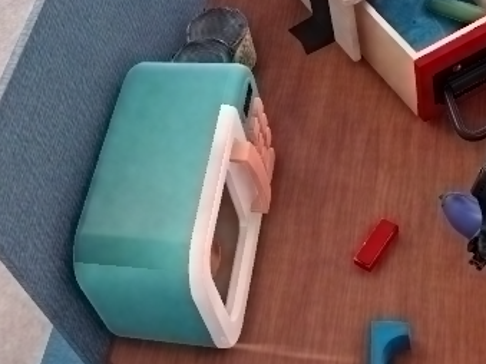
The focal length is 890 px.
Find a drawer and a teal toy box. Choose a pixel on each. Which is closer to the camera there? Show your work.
Drawer: at (460, 66), depth ≈ 80.6 cm
Teal toy box: at (204, 215), depth ≈ 66.4 cm
Compare the depths: 66.4 < 80.6
Closer: teal toy box
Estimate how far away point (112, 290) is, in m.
0.68
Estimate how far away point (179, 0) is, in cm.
94.7
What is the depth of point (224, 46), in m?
0.87
